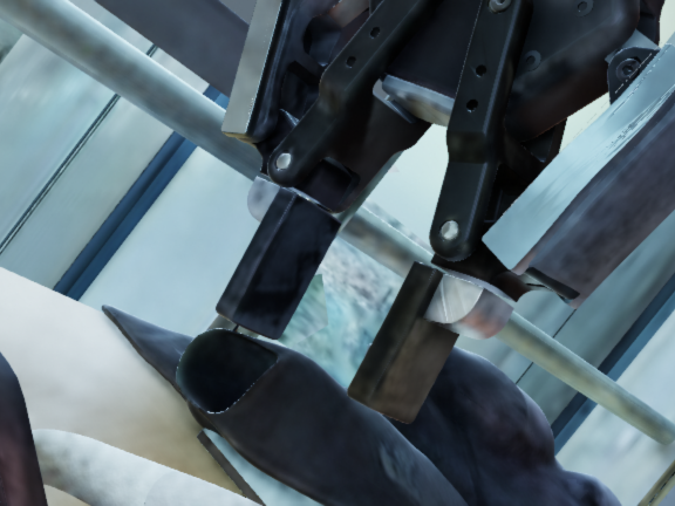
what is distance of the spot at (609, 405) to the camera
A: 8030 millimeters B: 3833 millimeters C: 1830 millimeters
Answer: C
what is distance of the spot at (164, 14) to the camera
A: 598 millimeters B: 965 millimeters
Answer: B
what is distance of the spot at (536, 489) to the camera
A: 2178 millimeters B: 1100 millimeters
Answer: B
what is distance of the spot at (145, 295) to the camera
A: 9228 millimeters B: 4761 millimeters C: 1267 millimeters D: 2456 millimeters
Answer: C
